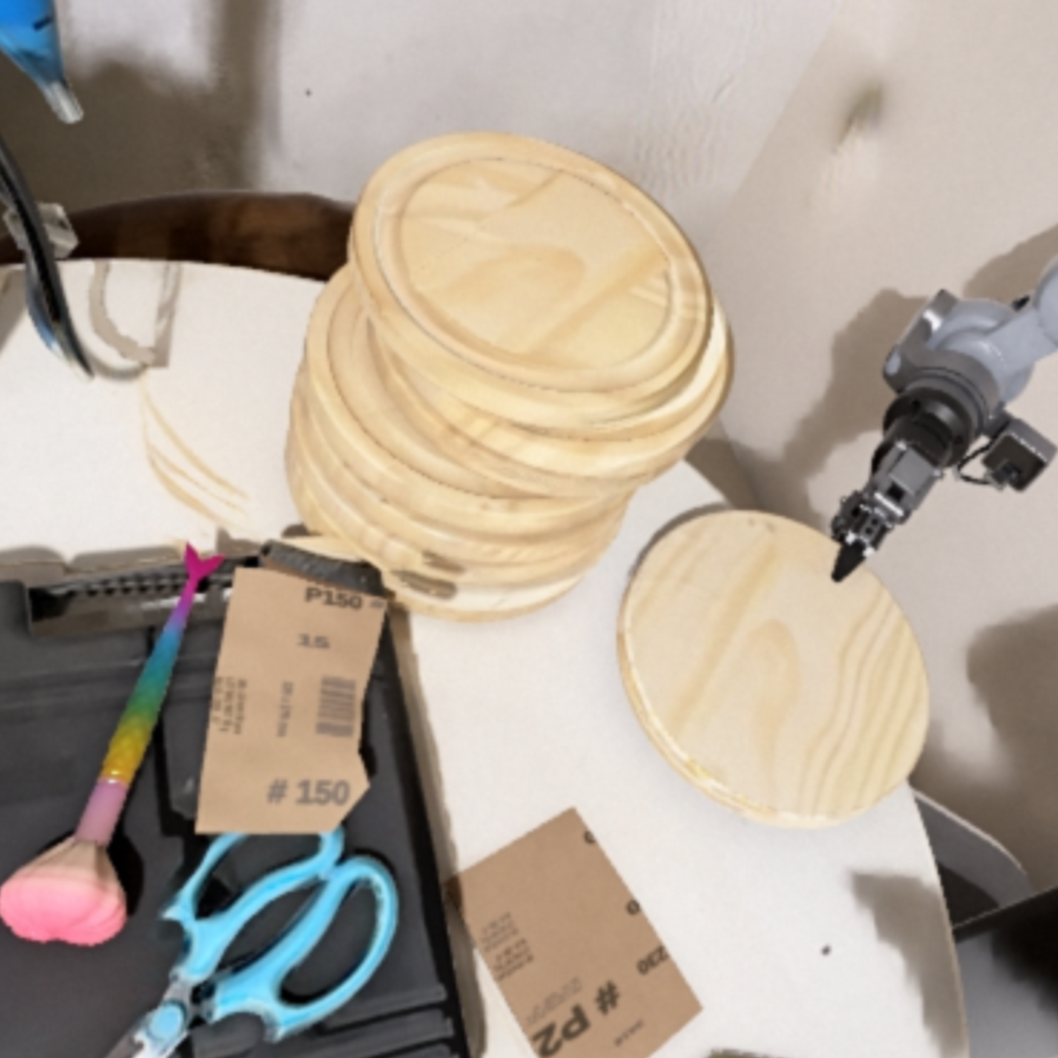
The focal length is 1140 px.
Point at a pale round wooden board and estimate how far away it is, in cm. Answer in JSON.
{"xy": [766, 652], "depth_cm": 68.7}
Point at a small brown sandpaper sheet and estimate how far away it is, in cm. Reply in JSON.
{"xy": [557, 944], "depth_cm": 59.1}
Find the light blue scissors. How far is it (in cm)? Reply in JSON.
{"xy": [144, 1053], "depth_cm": 44.8}
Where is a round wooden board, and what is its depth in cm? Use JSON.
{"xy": [520, 480], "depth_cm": 59.4}
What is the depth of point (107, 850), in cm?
49.1
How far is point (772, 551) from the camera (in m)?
0.734
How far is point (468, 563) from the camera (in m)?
0.612
